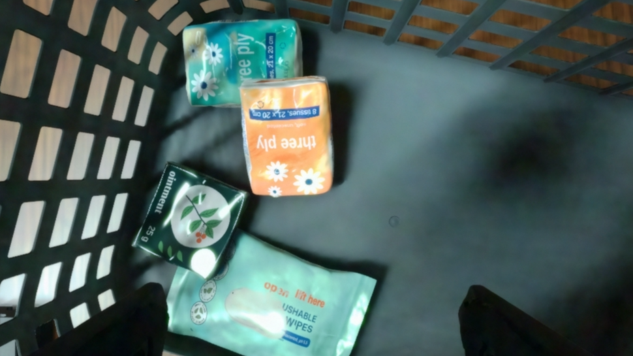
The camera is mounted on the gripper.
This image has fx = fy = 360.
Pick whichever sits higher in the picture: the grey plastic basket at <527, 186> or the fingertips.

the grey plastic basket at <527, 186>

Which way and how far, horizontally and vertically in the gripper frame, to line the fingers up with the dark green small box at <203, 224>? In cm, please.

left 7.0 centimeters, then down 6.2 centimeters

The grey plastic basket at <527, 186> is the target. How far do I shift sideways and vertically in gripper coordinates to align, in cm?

right 15.1 centimeters, then down 4.6 centimeters

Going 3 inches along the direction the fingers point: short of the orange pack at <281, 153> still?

yep

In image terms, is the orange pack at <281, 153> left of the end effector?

yep

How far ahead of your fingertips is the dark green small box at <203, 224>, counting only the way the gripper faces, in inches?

~5.2 inches

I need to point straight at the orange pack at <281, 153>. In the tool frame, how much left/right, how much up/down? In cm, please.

left 1.8 centimeters, then down 1.4 centimeters

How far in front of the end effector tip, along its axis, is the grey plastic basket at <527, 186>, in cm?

~16.1 centimeters

